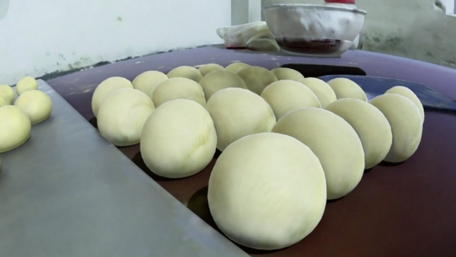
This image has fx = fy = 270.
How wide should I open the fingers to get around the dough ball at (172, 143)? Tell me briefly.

Approximately 0.030 metres.

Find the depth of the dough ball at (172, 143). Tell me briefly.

Depth: 0.093 metres.

